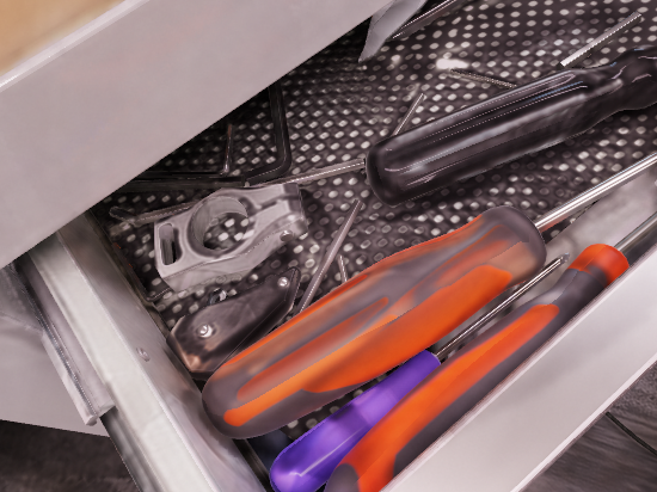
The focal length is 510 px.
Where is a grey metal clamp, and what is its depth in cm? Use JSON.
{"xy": [195, 260], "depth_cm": 17.4}
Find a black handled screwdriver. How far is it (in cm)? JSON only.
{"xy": [509, 123], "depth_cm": 17.1}
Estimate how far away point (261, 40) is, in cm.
12.7
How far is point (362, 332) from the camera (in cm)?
14.1
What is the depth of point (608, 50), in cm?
20.8
